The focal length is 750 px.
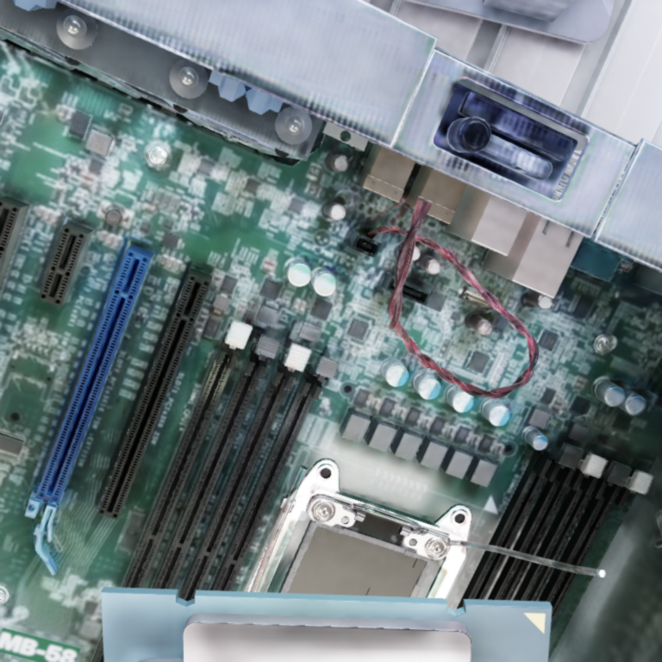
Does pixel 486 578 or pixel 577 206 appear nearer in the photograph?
pixel 577 206

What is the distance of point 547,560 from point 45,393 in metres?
0.174

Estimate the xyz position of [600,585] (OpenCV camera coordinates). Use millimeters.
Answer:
(109, 103, 303)

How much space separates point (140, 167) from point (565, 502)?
0.653 feet

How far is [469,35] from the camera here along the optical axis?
0.874 ft

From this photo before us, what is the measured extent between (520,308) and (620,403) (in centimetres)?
5.2

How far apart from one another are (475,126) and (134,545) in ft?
0.722

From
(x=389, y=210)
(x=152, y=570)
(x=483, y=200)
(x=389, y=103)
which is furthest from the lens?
(x=152, y=570)

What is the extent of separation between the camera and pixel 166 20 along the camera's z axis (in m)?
0.096

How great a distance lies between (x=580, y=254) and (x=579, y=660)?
0.164m

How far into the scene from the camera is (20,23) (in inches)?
5.05

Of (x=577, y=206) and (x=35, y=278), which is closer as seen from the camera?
(x=577, y=206)

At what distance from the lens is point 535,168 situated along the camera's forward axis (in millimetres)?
106

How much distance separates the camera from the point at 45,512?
0.828 ft

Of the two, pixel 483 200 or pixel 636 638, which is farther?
pixel 636 638

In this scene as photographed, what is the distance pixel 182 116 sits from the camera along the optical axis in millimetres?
251

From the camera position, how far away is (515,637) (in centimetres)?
7.4

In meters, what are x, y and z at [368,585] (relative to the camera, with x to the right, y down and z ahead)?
(0.014, 0.097, 0.286)

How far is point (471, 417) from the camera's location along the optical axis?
0.908 ft

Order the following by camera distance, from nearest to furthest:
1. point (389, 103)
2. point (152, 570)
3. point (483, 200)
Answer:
1. point (389, 103)
2. point (483, 200)
3. point (152, 570)

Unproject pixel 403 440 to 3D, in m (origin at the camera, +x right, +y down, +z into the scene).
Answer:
(0.026, 0.039, 0.268)

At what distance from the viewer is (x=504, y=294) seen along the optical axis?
267 millimetres

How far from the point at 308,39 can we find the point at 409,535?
21.9 centimetres
